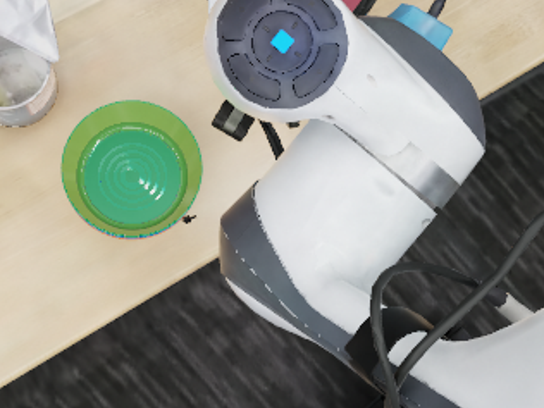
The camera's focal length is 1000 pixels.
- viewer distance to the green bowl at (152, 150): 90.8 cm.
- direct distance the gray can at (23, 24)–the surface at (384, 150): 40.8 cm.
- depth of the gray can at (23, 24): 82.8 cm.
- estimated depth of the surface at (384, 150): 54.4 cm.
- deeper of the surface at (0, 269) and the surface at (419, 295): The surface at (419, 295).
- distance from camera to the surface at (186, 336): 187.4 cm.
